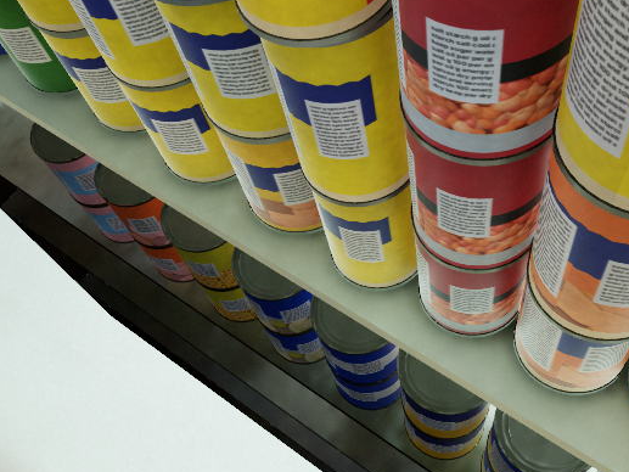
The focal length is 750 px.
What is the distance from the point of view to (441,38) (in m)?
0.184

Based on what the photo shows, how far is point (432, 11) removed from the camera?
178mm

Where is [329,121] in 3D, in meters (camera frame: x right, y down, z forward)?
(0.005, -0.040, 0.260)

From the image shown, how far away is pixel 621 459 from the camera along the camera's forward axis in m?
0.333

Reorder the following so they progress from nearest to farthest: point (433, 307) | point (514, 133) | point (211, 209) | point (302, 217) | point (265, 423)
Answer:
point (514, 133) → point (433, 307) → point (302, 217) → point (211, 209) → point (265, 423)

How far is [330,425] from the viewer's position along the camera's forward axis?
3.125 ft

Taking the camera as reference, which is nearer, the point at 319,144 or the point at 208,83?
the point at 319,144

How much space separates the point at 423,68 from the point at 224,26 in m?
0.103

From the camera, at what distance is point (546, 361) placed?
0.328 metres

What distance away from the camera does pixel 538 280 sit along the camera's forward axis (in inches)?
10.42

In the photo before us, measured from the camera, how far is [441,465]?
2.076 ft

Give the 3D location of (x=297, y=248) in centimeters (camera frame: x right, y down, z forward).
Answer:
(-0.9, 0.7, 41.1)

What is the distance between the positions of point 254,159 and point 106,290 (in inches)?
45.31

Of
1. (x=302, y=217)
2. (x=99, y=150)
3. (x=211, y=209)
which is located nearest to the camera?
(x=302, y=217)

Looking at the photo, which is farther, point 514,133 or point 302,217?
point 302,217

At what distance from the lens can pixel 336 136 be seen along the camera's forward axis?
268mm

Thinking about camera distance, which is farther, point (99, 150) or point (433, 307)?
point (99, 150)

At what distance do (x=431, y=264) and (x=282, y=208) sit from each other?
0.101 meters

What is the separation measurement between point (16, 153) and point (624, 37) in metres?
0.822

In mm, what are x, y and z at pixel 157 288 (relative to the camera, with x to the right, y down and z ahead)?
(-228, 77, 1079)

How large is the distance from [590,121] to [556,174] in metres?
0.038

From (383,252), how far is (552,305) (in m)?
0.106

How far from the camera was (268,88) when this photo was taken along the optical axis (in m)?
0.306
